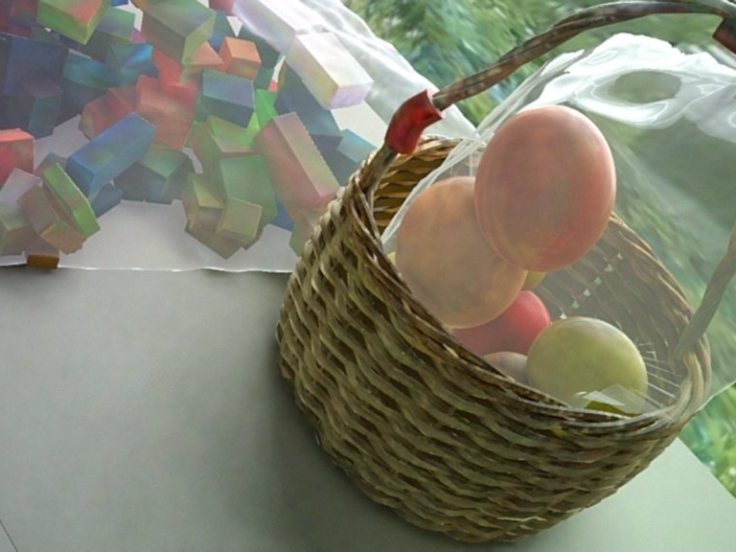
Give the depth of the tan wicker basket seen at 378,397 relative to the camera. Tell me briefly.
The distance from the camera to the tan wicker basket seen at 378,397 is 53.5 cm.
Give the depth of the spot at 262,442 relative to the camera. Tell me briefly.
The distance from the camera to the spot at 262,442 is 55.9 cm.
Give the depth of the spot at 195,303 relative to the camera. Tell me briefly.
The distance from the camera to the spot at 195,303 is 61.1 cm.
